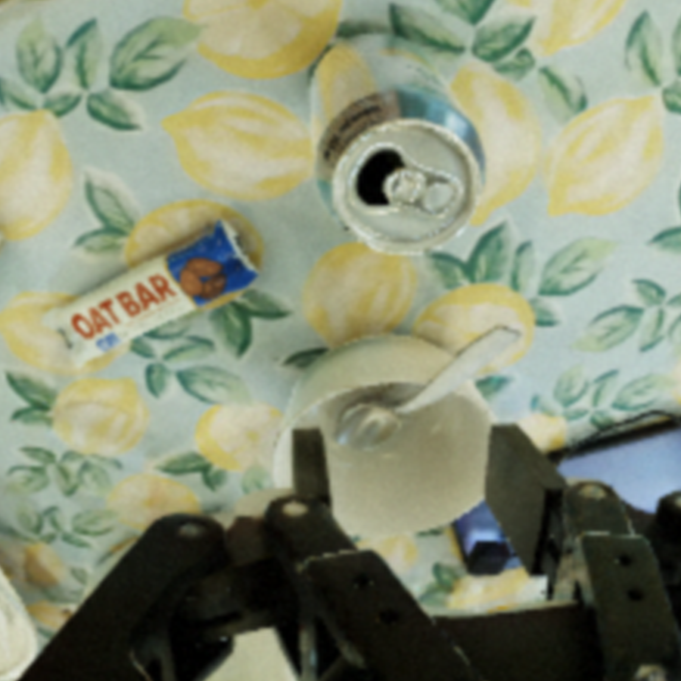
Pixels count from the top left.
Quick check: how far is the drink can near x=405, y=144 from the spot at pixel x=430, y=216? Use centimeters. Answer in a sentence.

I'd say 3.1 centimetres.

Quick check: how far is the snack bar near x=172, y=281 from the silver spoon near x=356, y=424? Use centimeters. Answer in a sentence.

I'd say 16.5 centimetres.

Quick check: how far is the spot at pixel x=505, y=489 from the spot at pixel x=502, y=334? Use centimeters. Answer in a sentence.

I'd say 17.6 centimetres.

